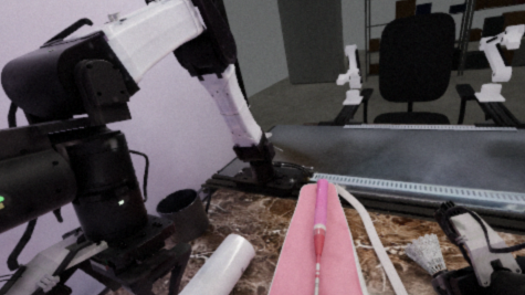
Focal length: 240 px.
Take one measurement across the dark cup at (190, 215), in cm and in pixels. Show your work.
Actual span ≈ 12.3 cm
Endpoints: (178, 190), (200, 235)
Span in pixels = √((200 − 178)² + (235 − 190)²) = 50 px
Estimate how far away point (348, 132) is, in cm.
94.4
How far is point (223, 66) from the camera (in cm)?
43.4
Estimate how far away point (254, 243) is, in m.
0.51
